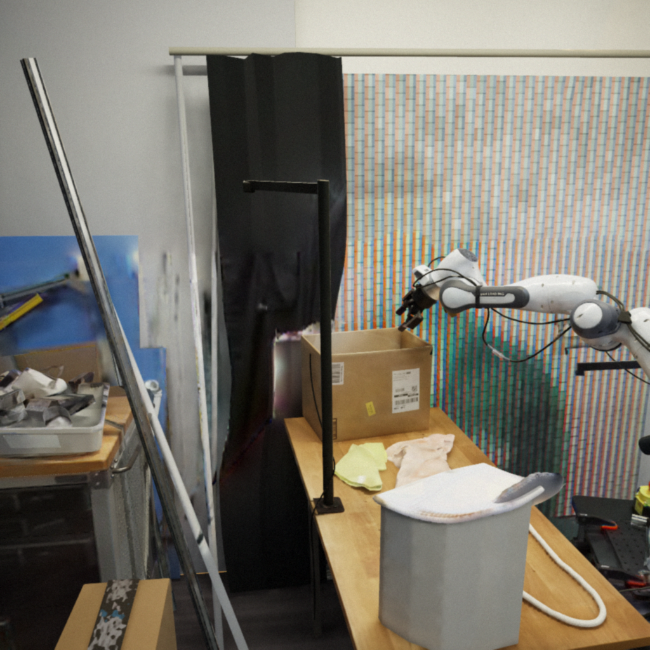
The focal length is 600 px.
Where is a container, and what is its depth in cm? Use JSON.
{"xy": [461, 557], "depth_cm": 108.2}
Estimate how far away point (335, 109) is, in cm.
214.4
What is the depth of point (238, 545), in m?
2.511
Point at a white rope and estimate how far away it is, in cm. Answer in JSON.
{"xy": [584, 584], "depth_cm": 130.3}
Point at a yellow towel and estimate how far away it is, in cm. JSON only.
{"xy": [357, 474], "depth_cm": 176.7}
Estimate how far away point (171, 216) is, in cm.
233.0
